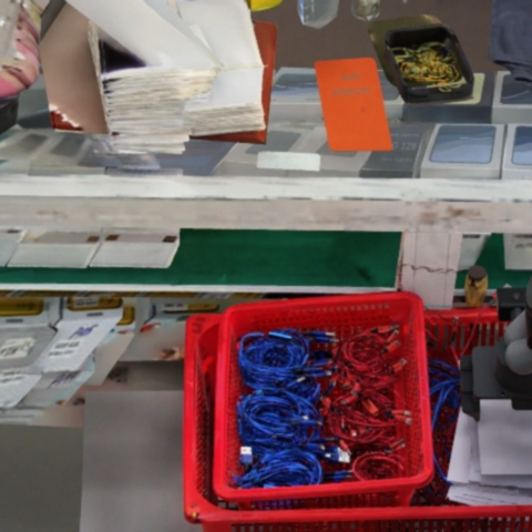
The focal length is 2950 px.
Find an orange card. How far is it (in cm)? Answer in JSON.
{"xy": [347, 89], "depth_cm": 344.9}
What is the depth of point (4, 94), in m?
3.369
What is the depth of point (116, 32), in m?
3.374
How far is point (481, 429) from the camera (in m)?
3.334
